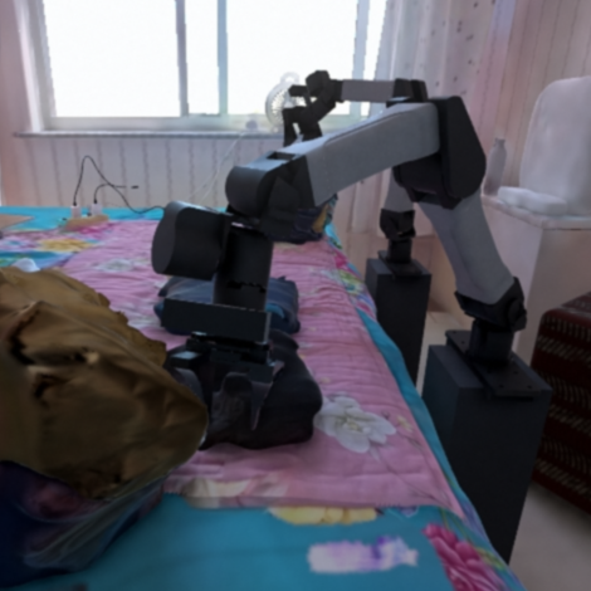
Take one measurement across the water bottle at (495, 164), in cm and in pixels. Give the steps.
Actual size ≈ 22.7 cm
Endpoints: (490, 197), (501, 138)
Size in pixels = √((501 - 490)² + (197 - 138)²) = 60 px
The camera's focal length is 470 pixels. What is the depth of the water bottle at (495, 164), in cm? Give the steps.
Depth = focal length × actual size / size in pixels = 470 × 22.7 / 60 = 177.8 cm
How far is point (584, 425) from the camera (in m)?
1.038
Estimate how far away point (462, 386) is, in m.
0.712
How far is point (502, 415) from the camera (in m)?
0.724
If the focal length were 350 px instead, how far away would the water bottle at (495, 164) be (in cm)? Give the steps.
Depth = focal length × actual size / size in pixels = 350 × 22.7 / 60 = 132.4 cm
